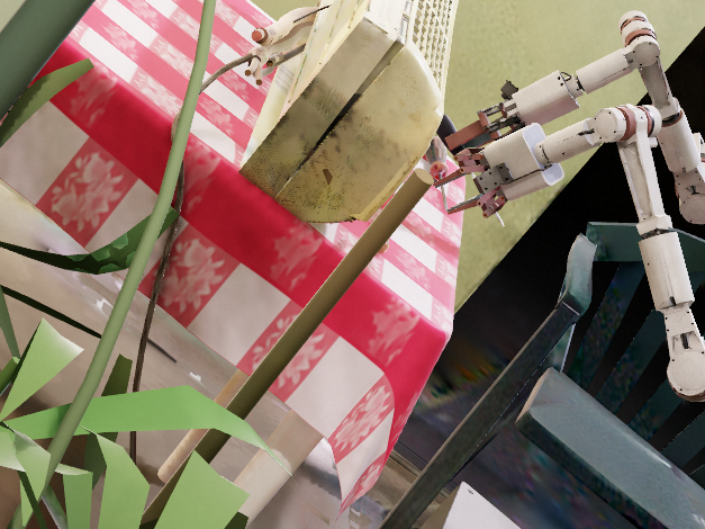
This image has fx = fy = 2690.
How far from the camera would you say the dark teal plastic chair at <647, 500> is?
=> Around 4.78 meters.
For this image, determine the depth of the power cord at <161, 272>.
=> The camera is 3.71 meters from the power cord at <161, 272>.
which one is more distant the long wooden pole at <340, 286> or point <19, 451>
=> The long wooden pole at <340, 286> is deeper.
